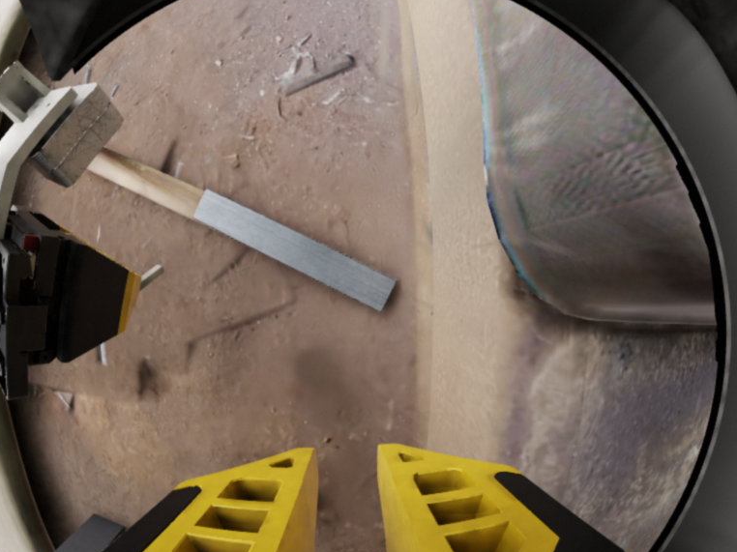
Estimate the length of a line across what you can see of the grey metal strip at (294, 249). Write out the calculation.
Physical size ≈ 15.2 cm
Opposite edges: (199, 202), (388, 296)
Apparent size = √((388 - 199)² + (296 - 202)²) = 211 px
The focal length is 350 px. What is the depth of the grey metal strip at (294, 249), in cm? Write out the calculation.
Distance = focal length × physical size / apparent size = 350 × 15.2 / 211 = 25.2 cm
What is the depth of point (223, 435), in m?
0.25
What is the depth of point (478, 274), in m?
0.16
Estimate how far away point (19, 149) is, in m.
0.09
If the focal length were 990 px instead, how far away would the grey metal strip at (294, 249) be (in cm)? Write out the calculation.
Distance = focal length × physical size / apparent size = 990 × 15.2 / 211 = 71.3 cm
